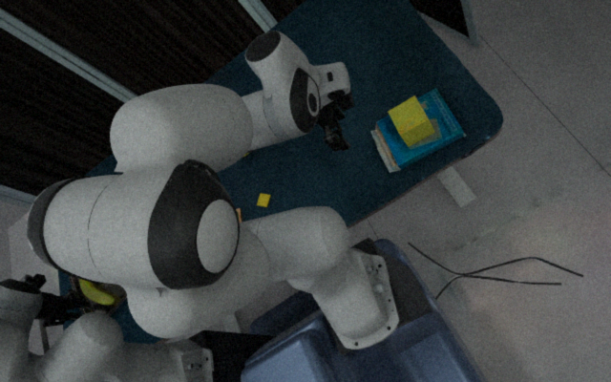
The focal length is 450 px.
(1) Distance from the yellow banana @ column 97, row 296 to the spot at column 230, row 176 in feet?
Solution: 1.8 feet
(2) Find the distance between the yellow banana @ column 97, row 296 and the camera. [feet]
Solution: 4.4 feet
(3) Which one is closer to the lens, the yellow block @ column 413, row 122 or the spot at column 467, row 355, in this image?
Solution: the yellow block @ column 413, row 122
